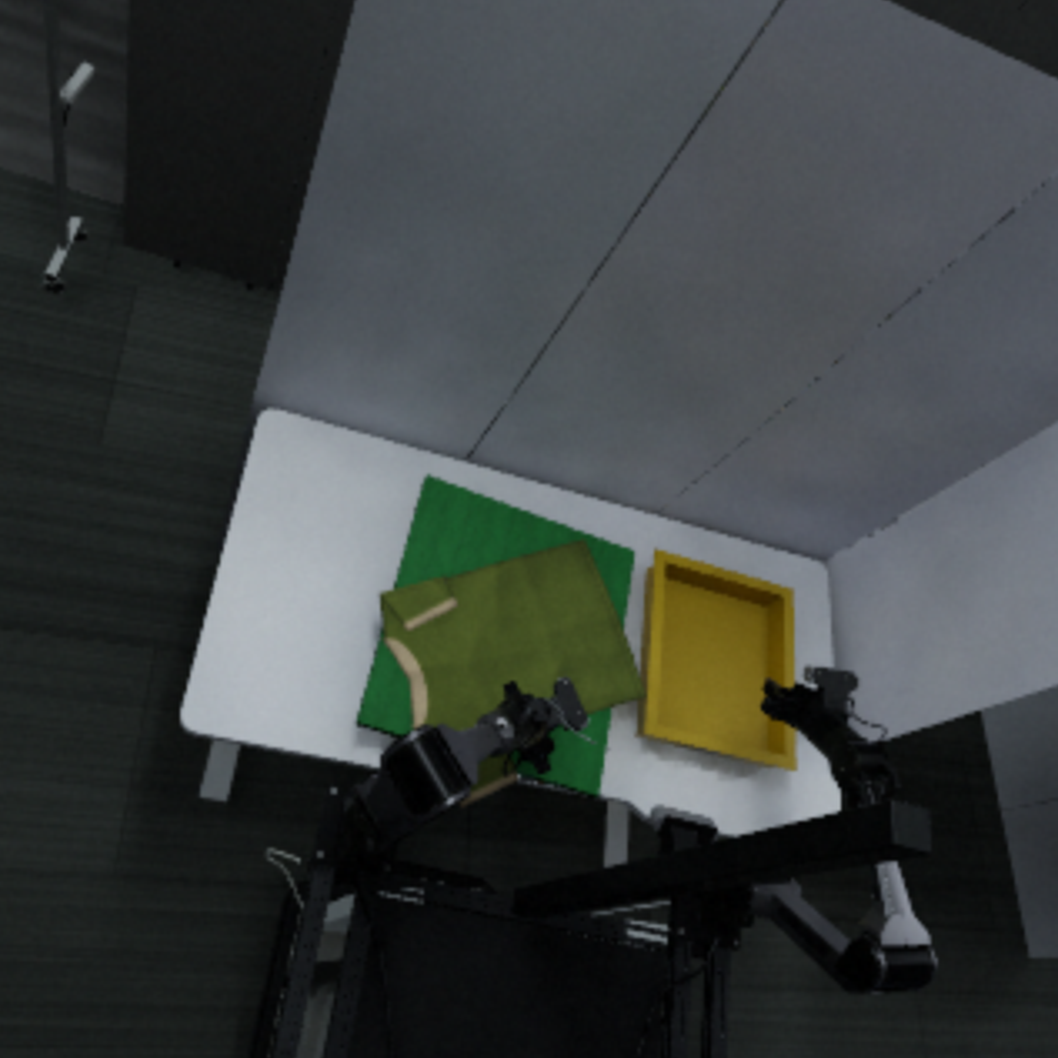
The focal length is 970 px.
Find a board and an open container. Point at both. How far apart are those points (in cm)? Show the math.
Board: pixel (442, 532), depth ≈ 168.8 cm
Open container: pixel (702, 692), depth ≈ 181.8 cm
Offset across the image ≈ 56.5 cm
Depth offset = 181.8 − 168.8 = 13.0 cm
Distance = √(offset across the image² + depth offset²) = √(56.5² + 13.0²) = 58.0 cm
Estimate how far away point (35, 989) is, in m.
1.910
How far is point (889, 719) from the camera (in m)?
1.816
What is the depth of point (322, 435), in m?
1.773
